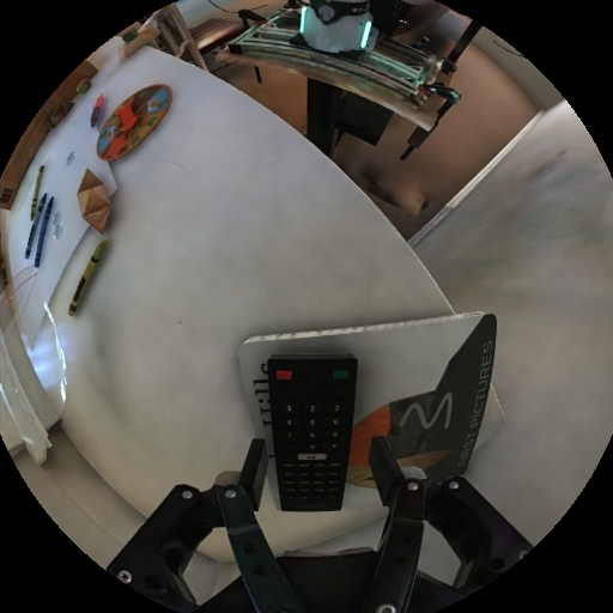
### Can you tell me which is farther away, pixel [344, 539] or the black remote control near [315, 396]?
pixel [344, 539]

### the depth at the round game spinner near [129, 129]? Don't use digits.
twelve centimetres

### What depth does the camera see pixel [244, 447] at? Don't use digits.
fifteen centimetres

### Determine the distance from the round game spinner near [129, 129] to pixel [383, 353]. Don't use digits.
twenty-nine centimetres

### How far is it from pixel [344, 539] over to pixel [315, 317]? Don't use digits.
twenty-six centimetres

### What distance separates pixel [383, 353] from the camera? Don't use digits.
thirteen centimetres

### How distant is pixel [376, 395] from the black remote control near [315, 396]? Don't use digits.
four centimetres

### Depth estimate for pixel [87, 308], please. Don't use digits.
fourteen centimetres

